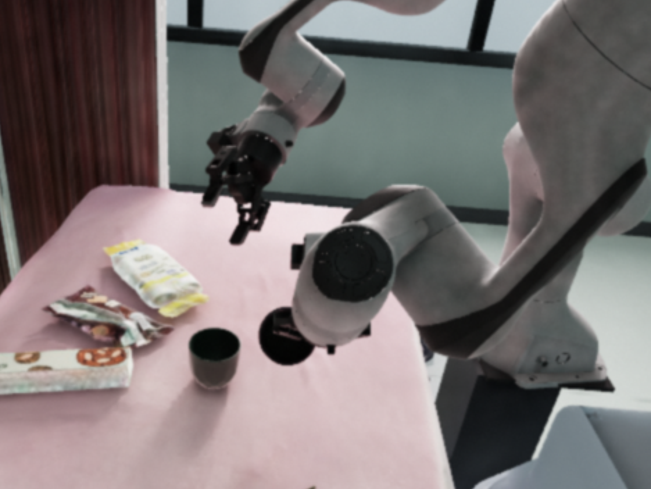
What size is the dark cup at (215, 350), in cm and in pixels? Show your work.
True size ~ 9.2 cm
Edges: (215, 328), (215, 388)
Size in the image = 388 - 328 = 60 px
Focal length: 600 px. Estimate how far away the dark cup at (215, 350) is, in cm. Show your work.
Distance from the camera = focal length * true size / size in the image = 600 * 9.2 / 60 = 92.0 cm
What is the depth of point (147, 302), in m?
1.04
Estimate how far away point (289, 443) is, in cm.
81.9
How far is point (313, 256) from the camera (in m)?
0.53
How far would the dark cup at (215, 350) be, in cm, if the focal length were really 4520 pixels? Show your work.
Distance from the camera = focal length * true size / size in the image = 4520 * 9.2 / 60 = 693.1 cm
